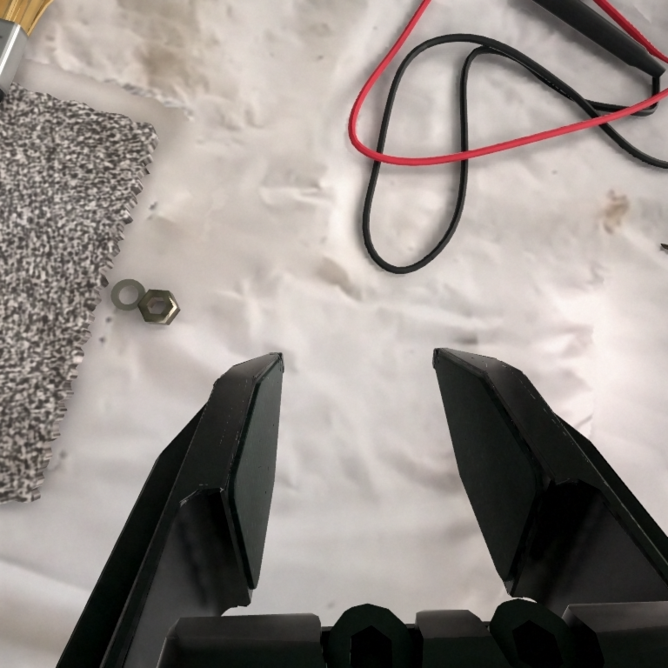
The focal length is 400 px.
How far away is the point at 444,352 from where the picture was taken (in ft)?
0.321

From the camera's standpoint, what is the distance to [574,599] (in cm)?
5.7

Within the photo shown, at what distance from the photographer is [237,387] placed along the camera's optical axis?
7.1 centimetres

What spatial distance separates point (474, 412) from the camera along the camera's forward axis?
0.252 feet

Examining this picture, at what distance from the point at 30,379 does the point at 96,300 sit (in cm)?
3.7

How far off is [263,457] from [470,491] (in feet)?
0.139

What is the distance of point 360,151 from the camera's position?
6.84 inches

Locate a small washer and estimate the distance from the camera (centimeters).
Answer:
(133, 306), 15.8 centimeters

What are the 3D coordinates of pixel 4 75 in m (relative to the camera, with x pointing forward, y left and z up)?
(0.161, 0.134, 0.105)

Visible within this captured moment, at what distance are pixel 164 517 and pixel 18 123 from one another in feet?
0.633

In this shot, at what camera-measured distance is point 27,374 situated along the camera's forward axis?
149 mm

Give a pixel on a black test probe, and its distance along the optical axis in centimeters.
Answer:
(643, 62), 19.7 centimeters

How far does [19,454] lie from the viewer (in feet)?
0.472

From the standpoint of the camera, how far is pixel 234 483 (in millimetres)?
55

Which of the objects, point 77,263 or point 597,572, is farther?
point 77,263

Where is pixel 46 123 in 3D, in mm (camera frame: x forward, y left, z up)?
(165, 120, 88)

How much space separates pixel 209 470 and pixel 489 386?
49 mm

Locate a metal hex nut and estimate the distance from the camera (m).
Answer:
(165, 320), 0.155 m

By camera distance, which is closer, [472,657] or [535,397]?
[472,657]
